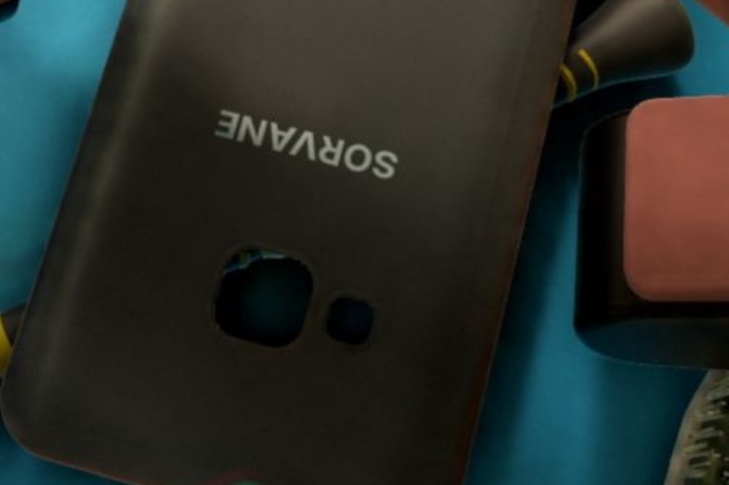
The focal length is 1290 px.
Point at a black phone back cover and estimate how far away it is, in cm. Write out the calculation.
Location: (341, 35)
Edge pixels: (107, 61), (532, 184)
Span in the image = √((532 − 107)² + (184 − 61)²) = 442 px
True span ≈ 5.3 cm
Distance from the camera = focal length × true span ÷ span in the image = 1290 × 5.3 ÷ 442 = 15.5 cm
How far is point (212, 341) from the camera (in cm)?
14.8
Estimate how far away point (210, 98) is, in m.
0.156
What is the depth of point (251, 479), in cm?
14.4
